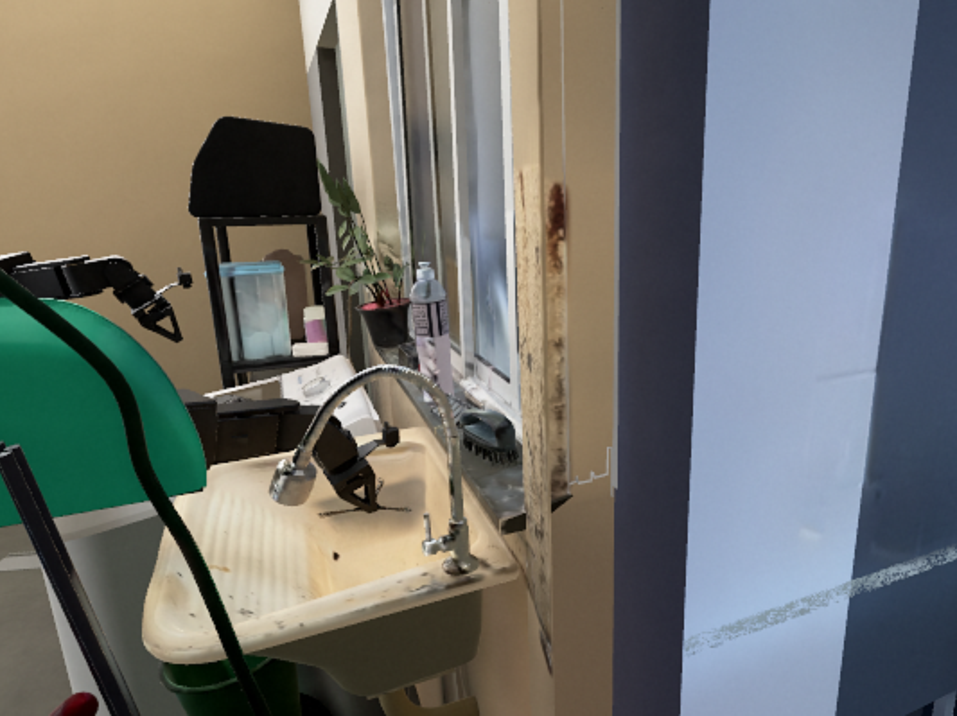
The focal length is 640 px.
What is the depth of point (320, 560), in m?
1.144
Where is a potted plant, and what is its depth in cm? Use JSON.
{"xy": [383, 331], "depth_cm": 160.2}
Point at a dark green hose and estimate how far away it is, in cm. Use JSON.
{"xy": [239, 668], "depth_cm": 68.1}
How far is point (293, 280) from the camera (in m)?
2.044
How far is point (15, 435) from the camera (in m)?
0.595
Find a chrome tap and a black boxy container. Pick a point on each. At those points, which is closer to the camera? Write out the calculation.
Chrome tap: at (456, 532), depth ≈ 81.6 cm
Black boxy container: at (280, 158), depth ≈ 170.5 cm
Depths: 81.6 < 170.5
Closer: chrome tap
